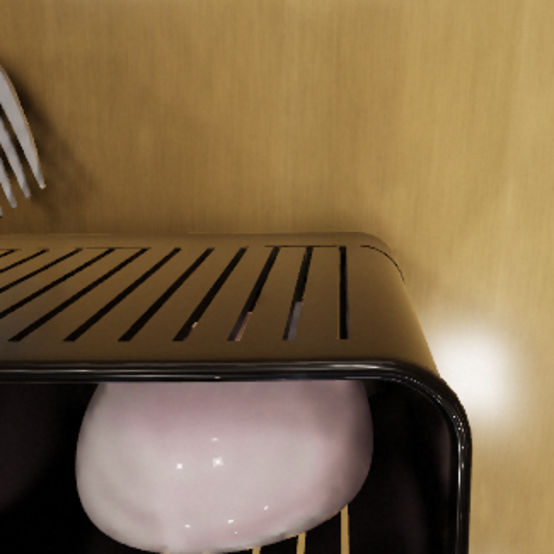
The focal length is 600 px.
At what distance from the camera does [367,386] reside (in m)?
0.202

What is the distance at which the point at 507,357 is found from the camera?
212 millimetres

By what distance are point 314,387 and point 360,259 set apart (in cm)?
4.1

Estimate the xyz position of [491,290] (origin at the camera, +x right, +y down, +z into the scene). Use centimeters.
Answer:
(7.5, 0.4, 20.5)

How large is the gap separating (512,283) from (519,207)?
2.7 cm

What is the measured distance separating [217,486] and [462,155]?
12.7 centimetres

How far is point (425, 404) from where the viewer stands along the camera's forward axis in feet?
0.423

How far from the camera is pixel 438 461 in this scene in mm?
113

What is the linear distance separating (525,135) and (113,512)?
15.7cm

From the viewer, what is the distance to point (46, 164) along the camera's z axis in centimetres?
20.8

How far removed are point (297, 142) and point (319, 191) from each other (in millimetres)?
18

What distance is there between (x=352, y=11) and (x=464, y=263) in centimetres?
9.2

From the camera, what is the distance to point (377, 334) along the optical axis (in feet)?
0.369

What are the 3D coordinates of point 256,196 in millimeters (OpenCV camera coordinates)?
(-6, -28, 204)

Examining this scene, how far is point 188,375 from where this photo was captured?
100mm

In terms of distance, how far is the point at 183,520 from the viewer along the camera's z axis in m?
0.128

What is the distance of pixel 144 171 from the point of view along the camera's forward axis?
205 mm

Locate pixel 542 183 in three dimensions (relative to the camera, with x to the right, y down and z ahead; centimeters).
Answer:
(8.9, -3.1, 19.1)
